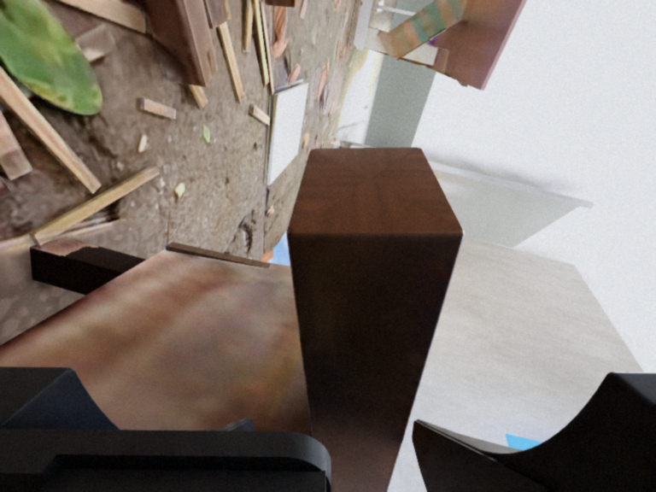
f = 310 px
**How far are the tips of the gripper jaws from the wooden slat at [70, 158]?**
36.9 centimeters.

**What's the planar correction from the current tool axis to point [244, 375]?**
Left 5.7 centimeters; down 2.1 centimeters.

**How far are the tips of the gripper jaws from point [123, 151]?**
42.6 centimeters.

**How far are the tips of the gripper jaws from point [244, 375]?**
8.1 centimeters.

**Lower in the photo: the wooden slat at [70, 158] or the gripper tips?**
The gripper tips.

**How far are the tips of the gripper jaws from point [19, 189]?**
36.7 centimeters.

